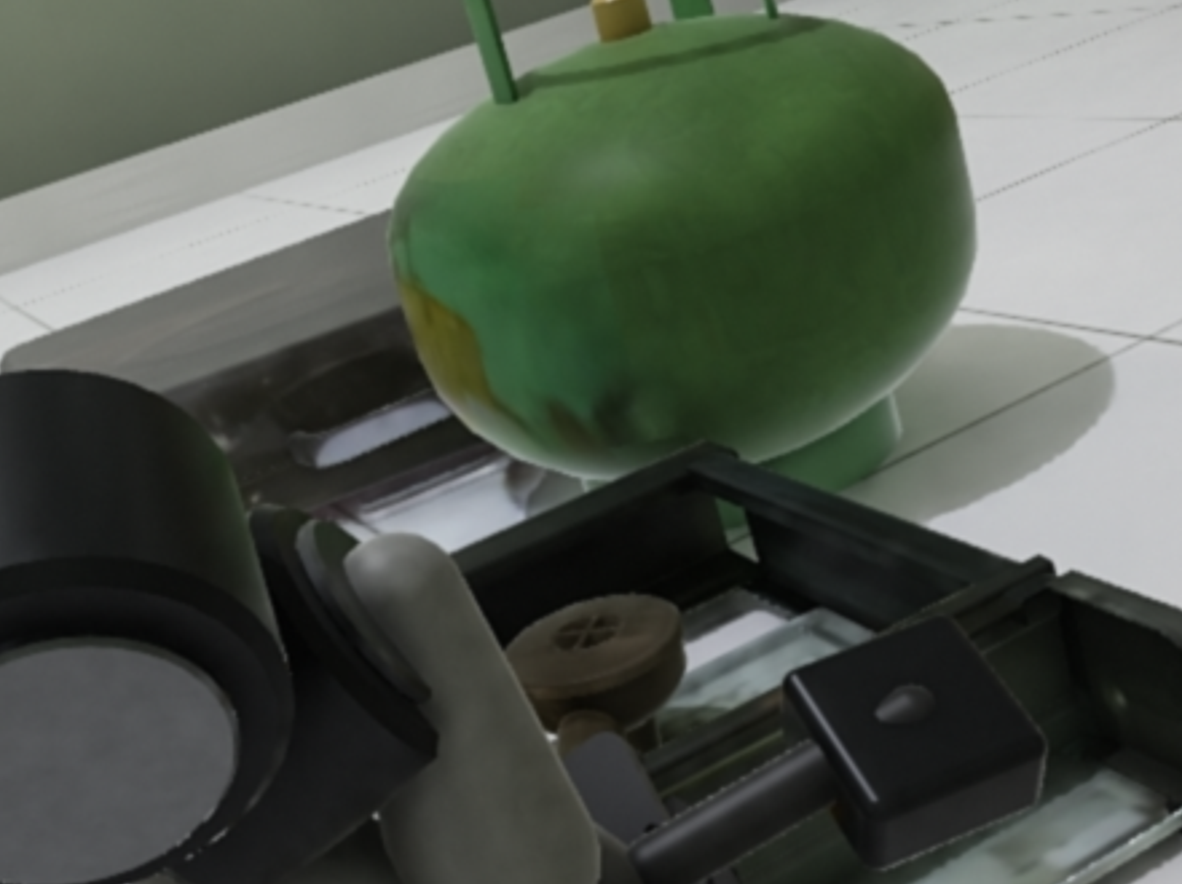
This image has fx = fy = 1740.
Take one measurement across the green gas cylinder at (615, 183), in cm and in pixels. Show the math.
Actual size ~ 28.1 cm
Edge pixels: (405, 183), (970, 183)
Size in pixels = 970 - 405 = 565 px
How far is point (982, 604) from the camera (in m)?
0.583
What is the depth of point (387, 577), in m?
0.308
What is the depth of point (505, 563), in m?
0.746
